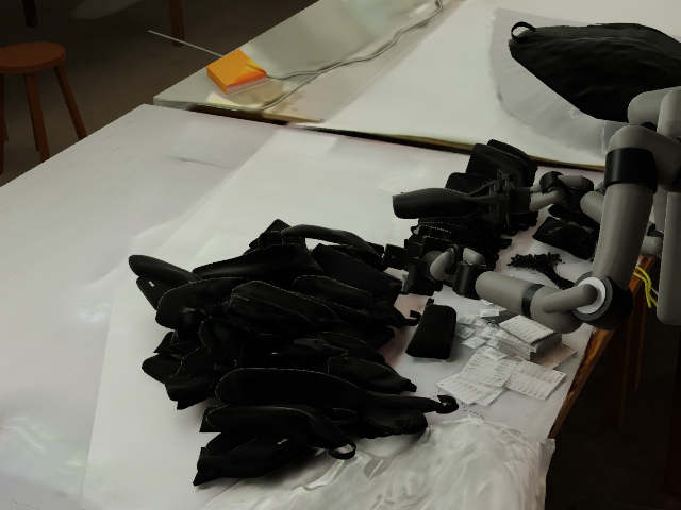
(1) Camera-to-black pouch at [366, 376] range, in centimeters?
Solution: ~222 centimeters.
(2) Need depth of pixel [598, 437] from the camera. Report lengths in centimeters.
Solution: ~337 centimeters.
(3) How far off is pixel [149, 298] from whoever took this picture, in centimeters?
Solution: ~244 centimeters.
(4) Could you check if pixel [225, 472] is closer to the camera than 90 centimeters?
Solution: No.
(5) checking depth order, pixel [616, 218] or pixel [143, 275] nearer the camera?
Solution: Pixel [616, 218].
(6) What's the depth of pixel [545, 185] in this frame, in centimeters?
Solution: ~260 centimeters.
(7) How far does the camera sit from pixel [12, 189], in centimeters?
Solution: ~323 centimeters.
